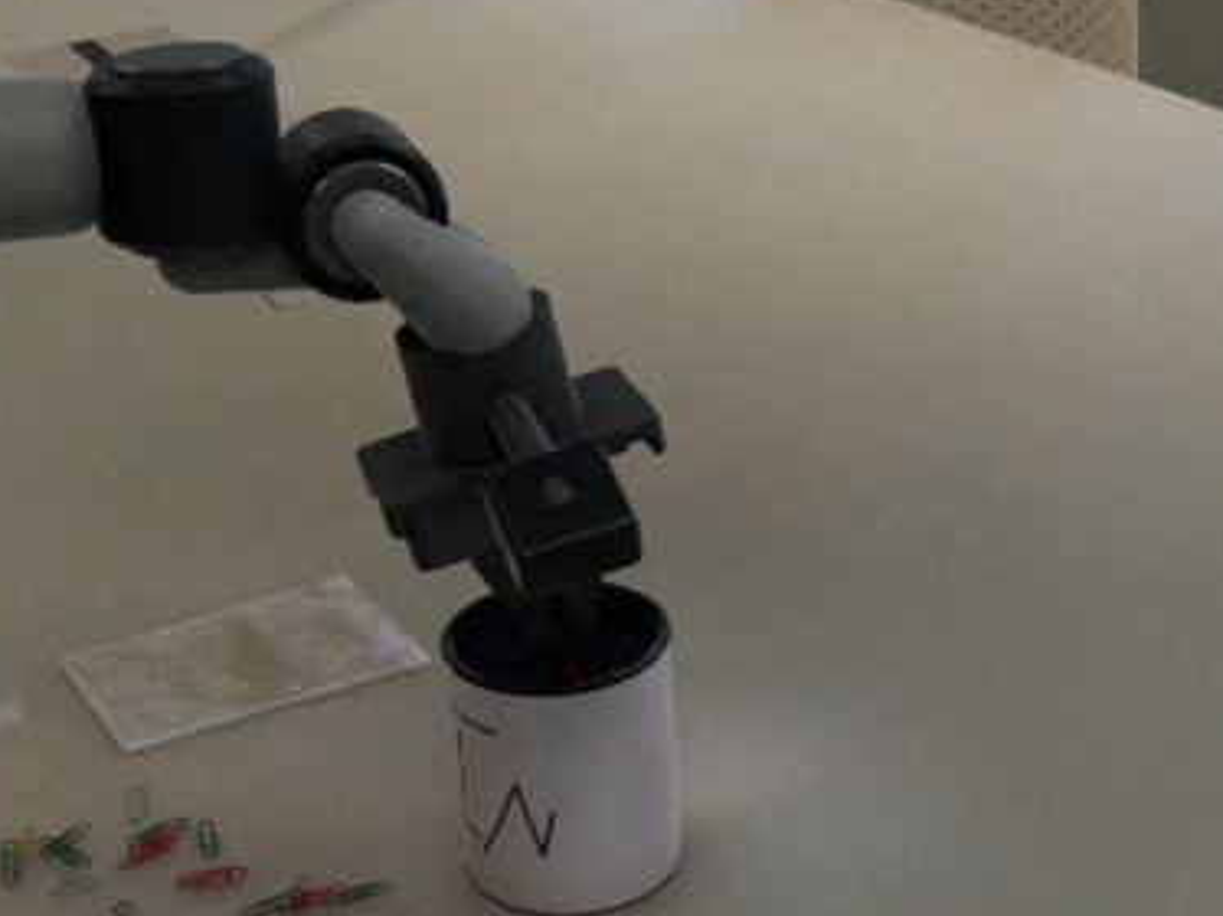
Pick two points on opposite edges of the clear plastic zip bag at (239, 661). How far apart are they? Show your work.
Physical size ≈ 14.3 cm
Edges: (92, 705), (391, 617)
Size in the image = √((391 - 92)² + (705 - 617)²) = 312 px
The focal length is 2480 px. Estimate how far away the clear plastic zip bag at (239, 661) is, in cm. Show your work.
Distance from the camera = focal length · physical size / size in the image = 2480 · 14.3 / 312 = 113.7 cm
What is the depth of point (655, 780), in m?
0.906
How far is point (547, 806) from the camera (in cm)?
89.3
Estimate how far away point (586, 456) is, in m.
0.805
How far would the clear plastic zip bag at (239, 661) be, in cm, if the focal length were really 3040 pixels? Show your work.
Distance from the camera = focal length · physical size / size in the image = 3040 · 14.3 / 312 = 139.3 cm
